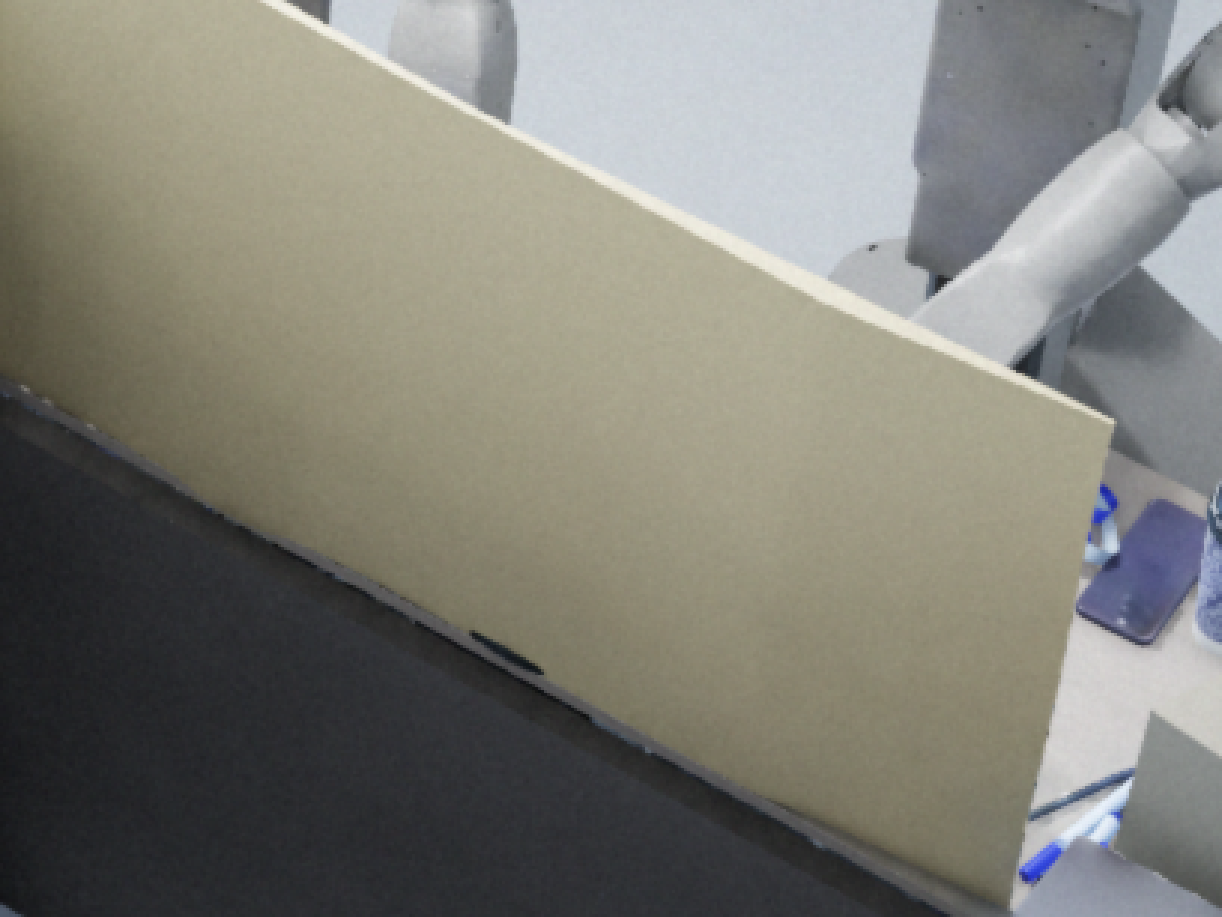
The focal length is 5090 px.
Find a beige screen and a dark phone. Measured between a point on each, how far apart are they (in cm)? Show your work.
Beige screen: pixel (491, 428), depth ≈ 418.3 cm
Dark phone: pixel (1163, 580), depth ≈ 451.3 cm
Offset in the image plane ≈ 60.3 cm
Depth offset = 451.3 - 418.3 = 33.0 cm
Distance = sqrt(offset in the image plane^2 + depth offset^2) = sqrt(60.3^2 + 33.0^2) = 68.7 cm
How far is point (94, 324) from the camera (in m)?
4.439
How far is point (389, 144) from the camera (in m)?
3.997
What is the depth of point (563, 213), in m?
3.921
